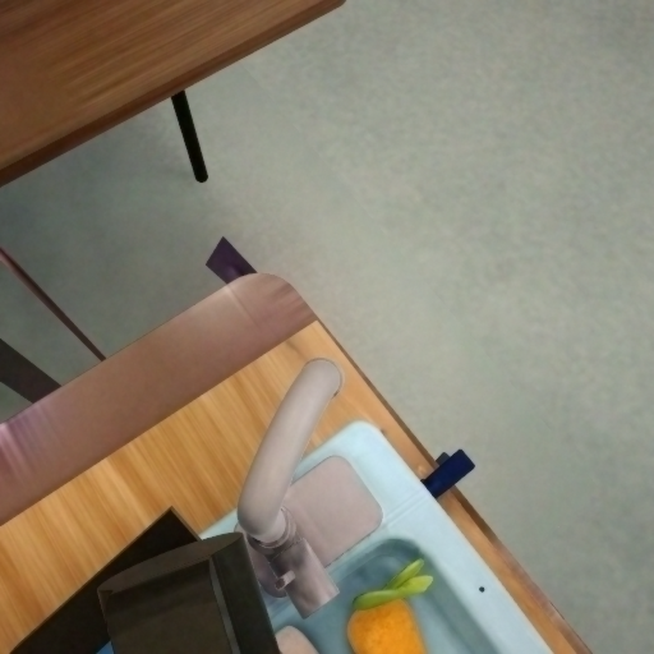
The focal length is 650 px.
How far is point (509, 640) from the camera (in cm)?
38.9
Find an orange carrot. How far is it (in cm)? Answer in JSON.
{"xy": [385, 620], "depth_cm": 40.4}
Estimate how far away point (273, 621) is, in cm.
40.6
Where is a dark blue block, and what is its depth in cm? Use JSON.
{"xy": [459, 460], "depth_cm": 46.6}
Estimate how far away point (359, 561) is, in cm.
43.2
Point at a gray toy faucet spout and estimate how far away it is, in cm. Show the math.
Position in the image: (312, 404)
Edges: (254, 541), (322, 356)
Size in pixels = sqrt((322 - 254)**2 + (541 - 356)**2) = 197 px
Actual size ~ 8.7 cm
Depth = focal length * actual size / size in pixels = 650 * 8.7 / 197 = 28.7 cm
